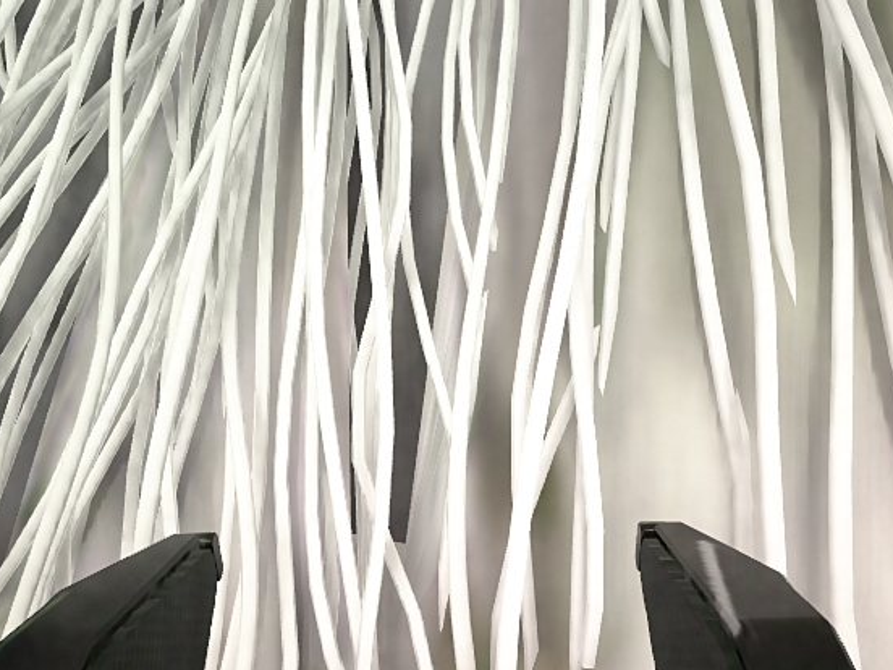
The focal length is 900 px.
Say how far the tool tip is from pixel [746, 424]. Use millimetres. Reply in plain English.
The Euclidean distance from the gripper fingertips to pixel [746, 424] is 84 millimetres.
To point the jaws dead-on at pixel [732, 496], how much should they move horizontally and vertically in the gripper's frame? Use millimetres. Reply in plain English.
To line the gripper up with pixel [732, 496] in its own frame, it should move 51 millimetres right and 31 millimetres down.
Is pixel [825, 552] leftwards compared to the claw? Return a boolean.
false
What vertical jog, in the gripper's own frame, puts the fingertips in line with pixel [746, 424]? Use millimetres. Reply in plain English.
The TCP, moving up or down in the end effector's frame to center on pixel [746, 424], needs to go 21 millimetres down.
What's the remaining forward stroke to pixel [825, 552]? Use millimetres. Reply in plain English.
Pixel [825, 552] lies ahead of the gripper tips, along the gripper axis, by 39 millimetres.
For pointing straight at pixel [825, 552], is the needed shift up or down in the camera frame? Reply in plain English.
As shown by the wrist cam, the gripper reaches pixel [825, 552] in aim by moving down.
